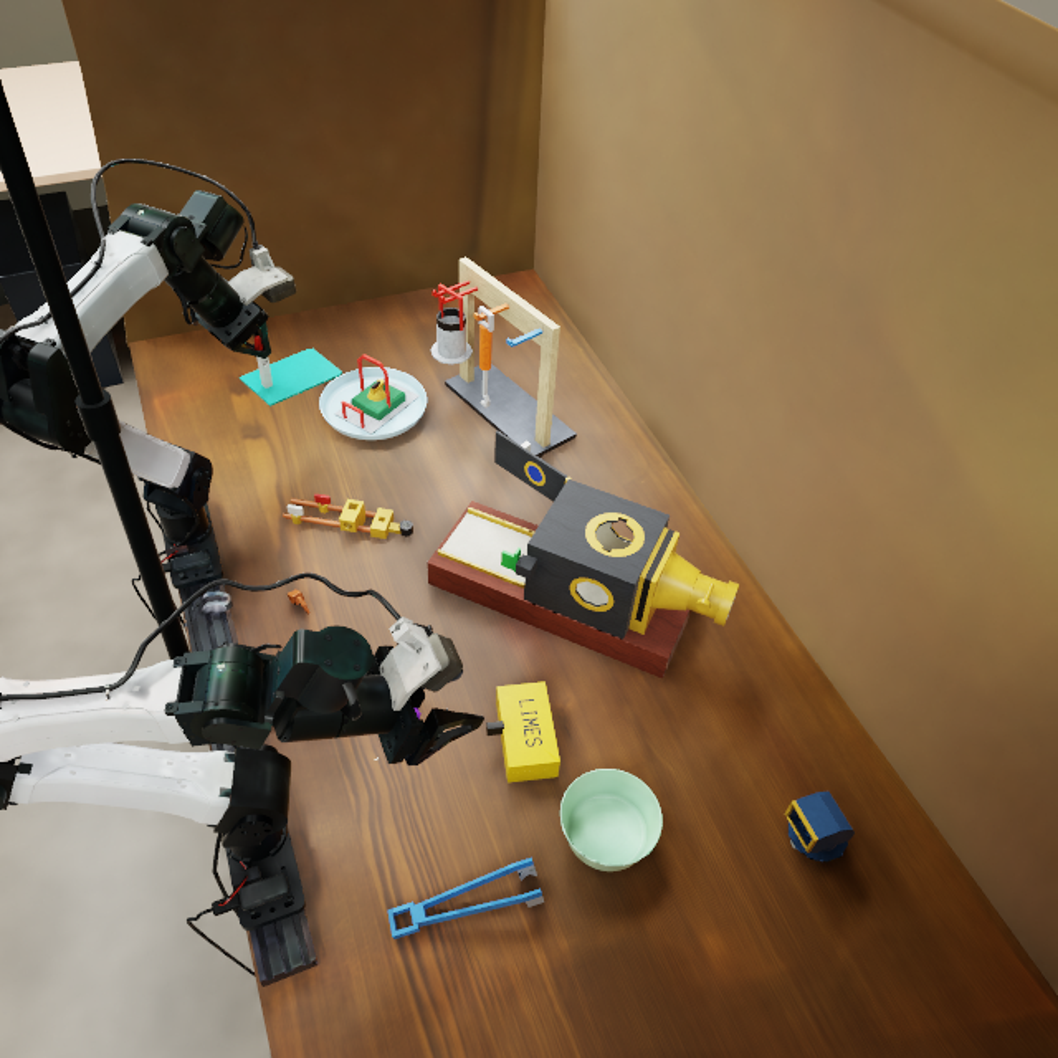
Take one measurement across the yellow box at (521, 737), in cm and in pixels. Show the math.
Real span ≈ 12.4 cm
Edge pixels: (511, 684), (529, 779)
Span in the image = √((529 - 511)² + (779 - 684)²) = 97 px
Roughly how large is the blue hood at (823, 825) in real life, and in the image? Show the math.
Real span ≈ 7.5 cm
Edge pixels: (790, 842), (844, 815)
Span in the image = √((844 - 790)² + (842 - 815)²) = 60 px
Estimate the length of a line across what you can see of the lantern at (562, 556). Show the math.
Real span ≈ 36.7 cm
Edge pixels: (468, 507), (687, 621)
Span in the image = √((687 - 468)² + (621 - 507)²) = 247 px
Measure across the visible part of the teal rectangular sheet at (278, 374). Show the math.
Real span ≈ 12.7 cm
Edge pixels: (249, 388), (322, 356)
Span in the image = √((322 - 249)² + (388 - 356)²) = 80 px
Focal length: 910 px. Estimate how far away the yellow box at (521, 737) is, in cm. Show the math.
Depth = focal length × real span / span in the image = 910 × 12.4 / 97 = 116.3 cm
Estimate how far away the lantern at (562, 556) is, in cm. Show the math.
Depth = focal length × real span / span in the image = 910 × 36.7 / 247 = 135.2 cm
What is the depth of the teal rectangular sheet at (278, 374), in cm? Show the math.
Depth = focal length × real span / span in the image = 910 × 12.7 / 80 = 144.5 cm
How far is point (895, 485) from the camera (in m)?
1.038
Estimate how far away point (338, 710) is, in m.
0.820
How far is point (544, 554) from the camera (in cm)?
118.0
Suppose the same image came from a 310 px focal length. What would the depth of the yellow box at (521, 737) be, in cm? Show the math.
Depth = focal length × real span / span in the image = 310 × 12.4 / 97 = 39.6 cm
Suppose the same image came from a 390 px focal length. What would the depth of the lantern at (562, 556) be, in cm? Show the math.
Depth = focal length × real span / span in the image = 390 × 36.7 / 247 = 57.9 cm
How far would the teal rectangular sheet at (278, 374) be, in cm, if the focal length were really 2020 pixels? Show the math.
Depth = focal length × real span / span in the image = 2020 × 12.7 / 80 = 320.7 cm
